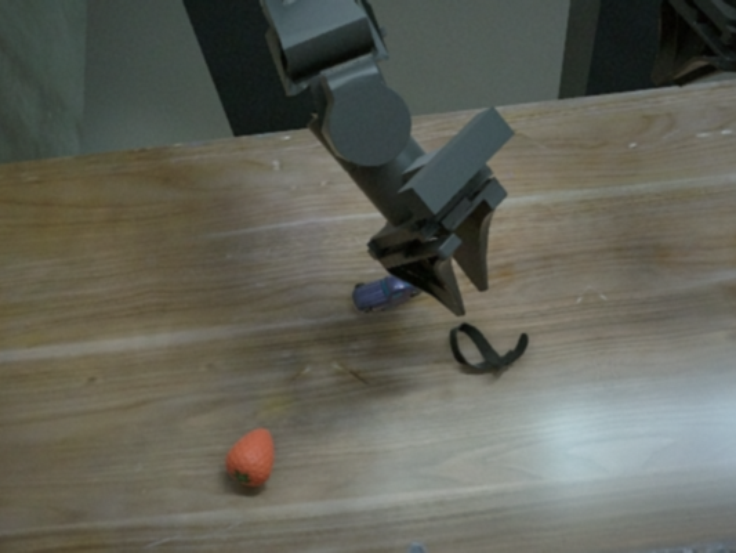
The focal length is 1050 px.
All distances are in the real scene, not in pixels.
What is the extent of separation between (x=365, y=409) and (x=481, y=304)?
148mm

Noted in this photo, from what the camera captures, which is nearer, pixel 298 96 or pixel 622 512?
pixel 622 512

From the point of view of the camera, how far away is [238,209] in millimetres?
1059

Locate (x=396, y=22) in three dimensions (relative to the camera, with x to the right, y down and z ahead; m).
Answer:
(0.061, -0.531, 2.201)

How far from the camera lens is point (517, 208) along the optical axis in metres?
1.03

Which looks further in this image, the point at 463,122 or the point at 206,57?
the point at 206,57

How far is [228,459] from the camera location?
0.92m

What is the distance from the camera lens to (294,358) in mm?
986

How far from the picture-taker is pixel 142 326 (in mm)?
1014

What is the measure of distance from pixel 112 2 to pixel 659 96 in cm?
155.3

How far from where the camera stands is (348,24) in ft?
2.52

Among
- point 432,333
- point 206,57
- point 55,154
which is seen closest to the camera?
point 432,333

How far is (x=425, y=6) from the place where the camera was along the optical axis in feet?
7.26

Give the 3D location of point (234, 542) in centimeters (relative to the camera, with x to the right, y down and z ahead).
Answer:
(-11.7, 23.2, 91.8)

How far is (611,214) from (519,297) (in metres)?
0.12

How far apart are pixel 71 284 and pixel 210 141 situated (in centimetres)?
20.5

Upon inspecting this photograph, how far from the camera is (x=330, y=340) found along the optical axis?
0.99m
